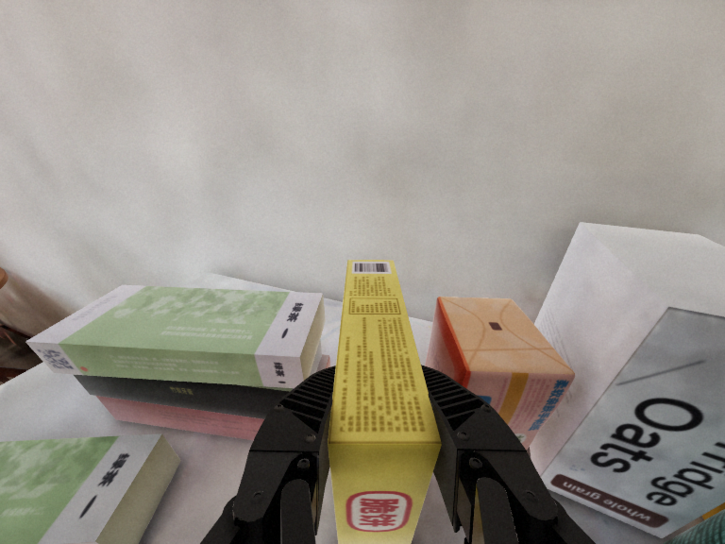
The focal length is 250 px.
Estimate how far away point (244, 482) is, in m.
0.07
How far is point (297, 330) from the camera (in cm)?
17.4
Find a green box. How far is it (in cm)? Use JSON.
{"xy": [275, 319], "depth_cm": 18.4}
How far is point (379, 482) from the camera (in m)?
0.10
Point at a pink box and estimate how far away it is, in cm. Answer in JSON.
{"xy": [229, 428], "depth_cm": 20.3}
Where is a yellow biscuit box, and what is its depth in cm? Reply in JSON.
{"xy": [378, 494], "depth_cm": 10.8}
